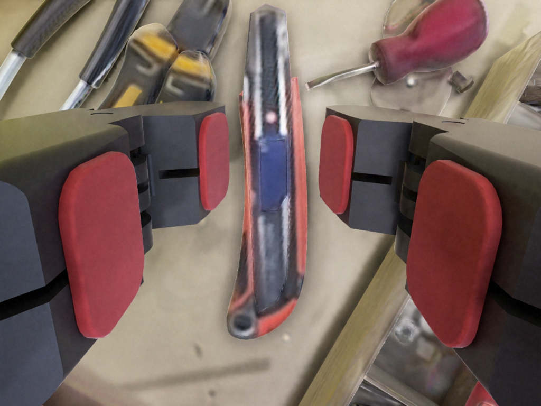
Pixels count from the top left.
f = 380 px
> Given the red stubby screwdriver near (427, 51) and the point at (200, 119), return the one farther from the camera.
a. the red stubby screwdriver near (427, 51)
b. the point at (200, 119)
a. the red stubby screwdriver near (427, 51)
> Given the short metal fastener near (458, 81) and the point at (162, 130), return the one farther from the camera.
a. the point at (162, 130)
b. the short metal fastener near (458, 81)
b. the short metal fastener near (458, 81)
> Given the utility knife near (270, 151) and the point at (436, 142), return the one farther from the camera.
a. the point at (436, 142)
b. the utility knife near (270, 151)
b. the utility knife near (270, 151)
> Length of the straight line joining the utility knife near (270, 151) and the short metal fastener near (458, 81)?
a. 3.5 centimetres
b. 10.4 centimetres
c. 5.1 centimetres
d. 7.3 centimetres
b. 10.4 centimetres
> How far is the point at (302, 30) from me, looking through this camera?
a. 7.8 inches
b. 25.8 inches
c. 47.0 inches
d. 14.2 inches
a. 7.8 inches
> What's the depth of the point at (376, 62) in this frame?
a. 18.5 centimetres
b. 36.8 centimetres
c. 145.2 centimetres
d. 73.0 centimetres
a. 18.5 centimetres
